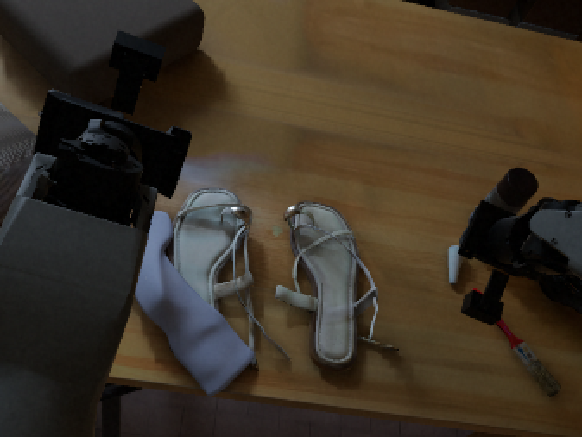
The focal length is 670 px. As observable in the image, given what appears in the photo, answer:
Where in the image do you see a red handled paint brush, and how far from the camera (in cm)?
[534,363], 91.0 cm

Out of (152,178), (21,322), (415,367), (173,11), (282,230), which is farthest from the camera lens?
(173,11)

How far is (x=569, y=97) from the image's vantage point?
1240 millimetres

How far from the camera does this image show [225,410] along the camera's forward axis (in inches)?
61.95

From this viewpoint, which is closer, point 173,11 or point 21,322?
point 21,322

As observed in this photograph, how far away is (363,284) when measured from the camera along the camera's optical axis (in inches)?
36.52

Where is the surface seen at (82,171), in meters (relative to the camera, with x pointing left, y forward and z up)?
(0.146, 0.465, 0.032)

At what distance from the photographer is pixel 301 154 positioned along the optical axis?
1.028 meters

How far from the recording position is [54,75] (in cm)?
94.5

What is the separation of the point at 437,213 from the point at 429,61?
1.074 ft

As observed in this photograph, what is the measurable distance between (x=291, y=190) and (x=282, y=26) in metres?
0.343

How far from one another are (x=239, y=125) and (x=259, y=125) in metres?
0.033

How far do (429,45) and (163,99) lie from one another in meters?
0.506

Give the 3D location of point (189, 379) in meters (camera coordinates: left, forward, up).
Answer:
(0.125, 0.799, -0.196)

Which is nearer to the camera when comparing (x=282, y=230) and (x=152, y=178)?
(x=152, y=178)

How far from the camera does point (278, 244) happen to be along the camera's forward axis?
3.058 ft

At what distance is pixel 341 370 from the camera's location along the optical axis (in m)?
0.842

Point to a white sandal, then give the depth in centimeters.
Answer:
(308,225), 91.4 centimeters

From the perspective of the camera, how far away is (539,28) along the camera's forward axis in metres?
2.098
